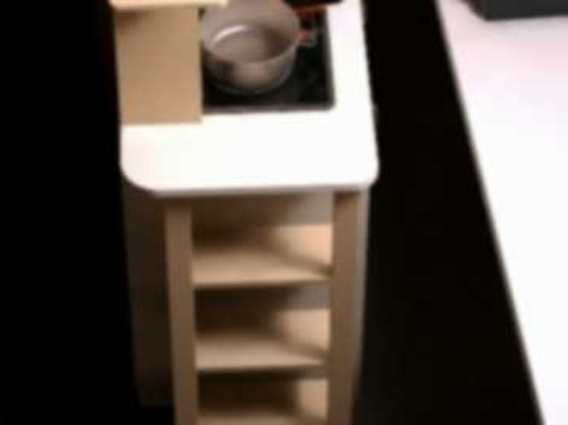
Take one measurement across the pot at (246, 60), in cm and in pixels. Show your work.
Physical size ≈ 12.4 cm
Edge pixels: (205, 10), (291, 67)
Size in pixels = √((291 − 205)² + (67 − 10)²) = 103 px
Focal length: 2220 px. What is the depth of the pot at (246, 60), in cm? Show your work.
Distance = focal length × physical size / size in pixels = 2220 × 12.4 / 103 = 267.3 cm
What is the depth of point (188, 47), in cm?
251.9
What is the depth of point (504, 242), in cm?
261.3
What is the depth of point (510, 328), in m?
3.077
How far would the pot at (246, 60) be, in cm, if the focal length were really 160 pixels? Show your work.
Distance = focal length × physical size / size in pixels = 160 × 12.4 / 103 = 19.3 cm
